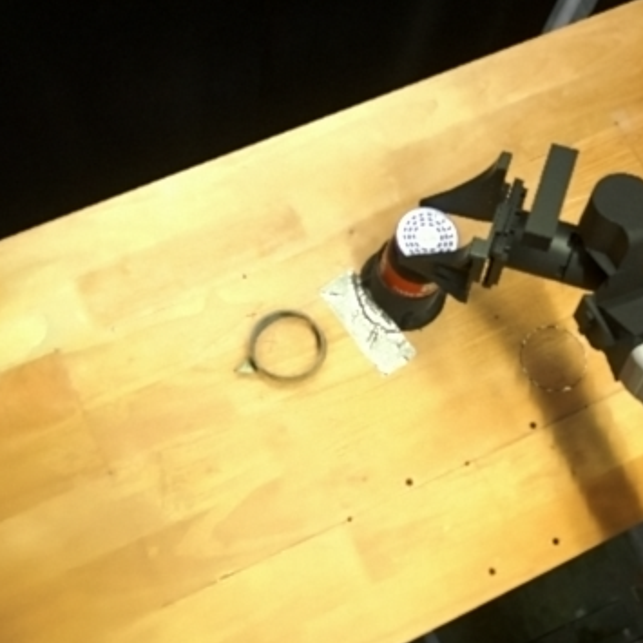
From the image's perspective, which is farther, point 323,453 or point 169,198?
point 169,198

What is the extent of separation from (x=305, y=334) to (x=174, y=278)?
0.16 m

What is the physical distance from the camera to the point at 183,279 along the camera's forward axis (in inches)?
41.13

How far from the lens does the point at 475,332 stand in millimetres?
1058

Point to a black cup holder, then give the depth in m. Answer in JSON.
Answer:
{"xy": [366, 312], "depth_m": 1.047}

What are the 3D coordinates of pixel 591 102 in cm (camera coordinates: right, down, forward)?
(34.2, -27.6, 117.6)

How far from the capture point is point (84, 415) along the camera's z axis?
98.2cm

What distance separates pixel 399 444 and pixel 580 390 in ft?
0.74

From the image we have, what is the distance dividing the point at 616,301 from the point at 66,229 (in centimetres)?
61.0

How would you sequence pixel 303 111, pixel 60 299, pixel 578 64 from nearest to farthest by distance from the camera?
pixel 60 299, pixel 578 64, pixel 303 111

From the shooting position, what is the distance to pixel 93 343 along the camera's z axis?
1.01 meters

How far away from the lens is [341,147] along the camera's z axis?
1121mm

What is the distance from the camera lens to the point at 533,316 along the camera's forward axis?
1.07 meters

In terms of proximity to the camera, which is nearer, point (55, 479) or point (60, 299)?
point (55, 479)

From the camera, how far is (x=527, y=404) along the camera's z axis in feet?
3.39

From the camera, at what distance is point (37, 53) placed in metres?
1.20

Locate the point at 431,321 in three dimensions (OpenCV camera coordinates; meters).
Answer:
(0.128, 0.001, 1.054)

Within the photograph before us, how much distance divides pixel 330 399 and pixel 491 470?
0.20 m
